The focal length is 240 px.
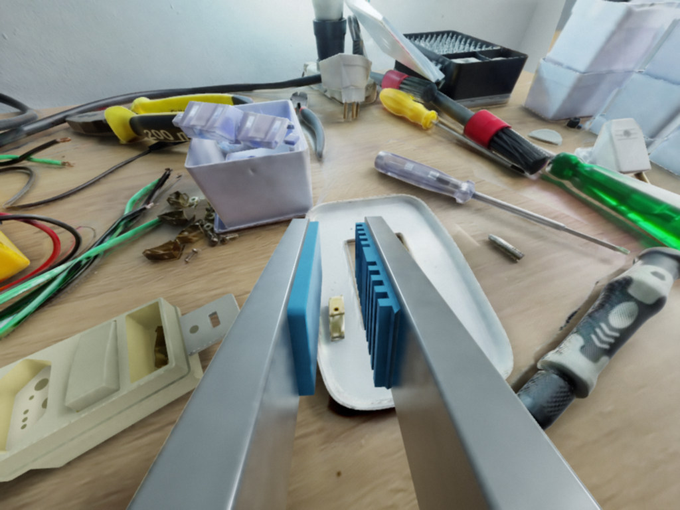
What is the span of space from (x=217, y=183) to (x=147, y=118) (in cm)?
15.6

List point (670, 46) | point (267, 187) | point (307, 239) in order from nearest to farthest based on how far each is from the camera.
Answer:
1. point (307, 239)
2. point (267, 187)
3. point (670, 46)

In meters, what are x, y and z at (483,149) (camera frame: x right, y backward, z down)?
(0.131, -0.222, -0.097)

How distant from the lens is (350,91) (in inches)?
10.39

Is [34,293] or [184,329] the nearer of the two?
[184,329]

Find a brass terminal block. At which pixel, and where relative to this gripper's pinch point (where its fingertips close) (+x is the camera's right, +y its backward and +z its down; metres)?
(337,319), offset (0.000, -0.032, 0.033)

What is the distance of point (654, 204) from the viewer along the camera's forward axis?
14.8 centimetres

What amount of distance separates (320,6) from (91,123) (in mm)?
276

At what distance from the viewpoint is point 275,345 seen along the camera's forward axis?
3.1cm

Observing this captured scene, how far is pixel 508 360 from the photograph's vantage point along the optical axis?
0.348ft

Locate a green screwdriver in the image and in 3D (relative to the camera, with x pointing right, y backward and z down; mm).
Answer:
[603, 185], at (181, -166, -48)

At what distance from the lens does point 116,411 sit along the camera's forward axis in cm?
8.4

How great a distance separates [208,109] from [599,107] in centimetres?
38.5

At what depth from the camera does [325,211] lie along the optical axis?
0.574 feet

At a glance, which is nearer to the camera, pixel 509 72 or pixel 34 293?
pixel 34 293

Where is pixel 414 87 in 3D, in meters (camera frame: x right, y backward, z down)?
(0.085, -0.278, -0.193)

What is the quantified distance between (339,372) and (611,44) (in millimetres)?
354

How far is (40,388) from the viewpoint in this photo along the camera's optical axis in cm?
9.1

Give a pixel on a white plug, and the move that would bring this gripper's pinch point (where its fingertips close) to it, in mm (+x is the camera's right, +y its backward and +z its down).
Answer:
(346, 77), offset (7, -170, -186)

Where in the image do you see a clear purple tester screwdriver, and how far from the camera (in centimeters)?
(406, 172), 19.0 centimeters

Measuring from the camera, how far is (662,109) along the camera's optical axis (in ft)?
0.657
